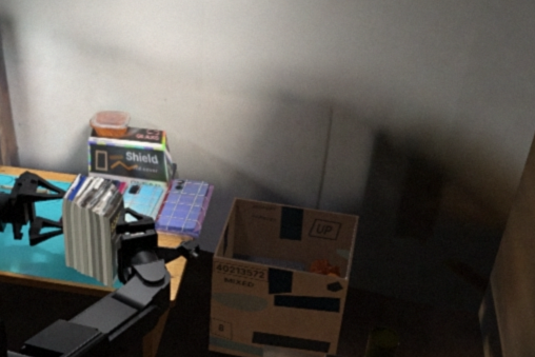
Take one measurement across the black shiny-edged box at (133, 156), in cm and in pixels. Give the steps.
Real span ≈ 18.0 cm
Endpoints: (88, 152), (171, 160)
Apparent span = √((171 − 88)² + (160 − 152)²) = 83 px
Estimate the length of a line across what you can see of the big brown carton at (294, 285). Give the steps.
Real span ≈ 25.9 cm
Endpoints: (212, 272), (346, 294)
Apparent span = √((346 − 212)² + (294 − 272)²) = 136 px
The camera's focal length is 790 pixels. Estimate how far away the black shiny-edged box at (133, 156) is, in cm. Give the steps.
Distance from the camera = focal length × real span ÷ apparent span = 790 × 18.0 ÷ 83 = 171.3 cm
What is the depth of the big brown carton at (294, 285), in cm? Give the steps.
Distance from the camera = focal length × real span ÷ apparent span = 790 × 25.9 ÷ 136 = 150.4 cm
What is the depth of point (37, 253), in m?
1.533
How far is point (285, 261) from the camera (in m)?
1.737
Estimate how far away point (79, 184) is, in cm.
144.6
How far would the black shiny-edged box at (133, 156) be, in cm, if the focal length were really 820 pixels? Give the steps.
Distance from the camera = focal length × real span ÷ apparent span = 820 × 18.0 ÷ 83 = 177.8 cm
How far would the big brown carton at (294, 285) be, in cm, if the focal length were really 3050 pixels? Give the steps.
Distance from the camera = focal length × real span ÷ apparent span = 3050 × 25.9 ÷ 136 = 580.8 cm
